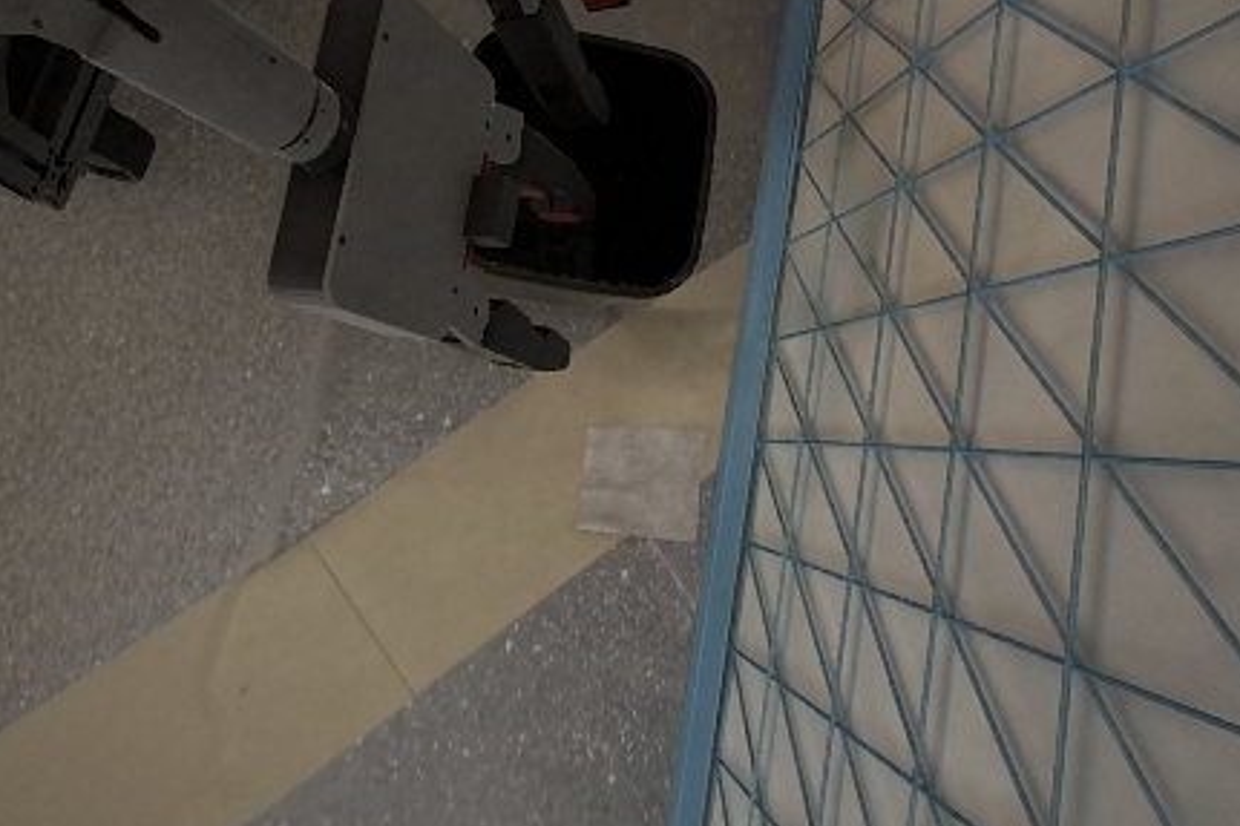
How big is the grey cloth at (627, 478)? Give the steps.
Physical span ≈ 13.5 cm
Opposite edges: (581, 473), (698, 486)
Span in pixels = √((698 − 581)² + (486 − 473)²) = 118 px
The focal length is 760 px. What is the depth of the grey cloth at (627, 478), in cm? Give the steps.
Depth = focal length × physical span / span in pixels = 760 × 13.5 / 118 = 86.9 cm
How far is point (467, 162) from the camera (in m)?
0.472
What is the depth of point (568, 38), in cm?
57.3
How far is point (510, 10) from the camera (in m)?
0.536
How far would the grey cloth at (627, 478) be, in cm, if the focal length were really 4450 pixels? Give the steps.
Depth = focal length × physical span / span in pixels = 4450 × 13.5 / 118 = 509.1 cm
